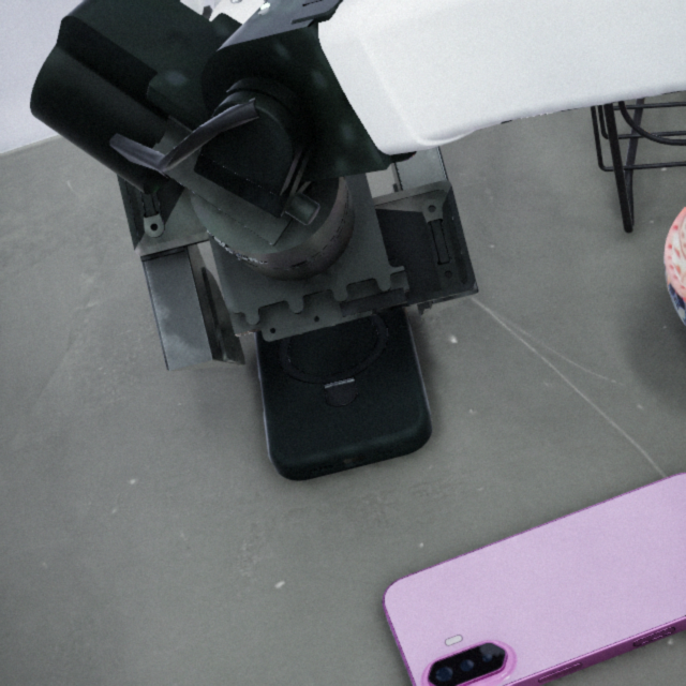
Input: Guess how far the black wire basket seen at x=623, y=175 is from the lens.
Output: ~31.0 inches.
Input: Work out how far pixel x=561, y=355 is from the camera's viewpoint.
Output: ~30.1 inches.
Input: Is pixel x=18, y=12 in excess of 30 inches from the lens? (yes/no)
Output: Yes.
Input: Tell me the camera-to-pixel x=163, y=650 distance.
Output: ~27.1 inches.
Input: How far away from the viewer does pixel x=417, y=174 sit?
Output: ~28.5 inches.
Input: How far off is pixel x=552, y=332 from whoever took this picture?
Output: ~30.6 inches.
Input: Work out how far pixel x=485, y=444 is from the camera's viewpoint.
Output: ~28.9 inches.
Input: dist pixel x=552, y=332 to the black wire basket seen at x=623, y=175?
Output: ~3.3 inches.
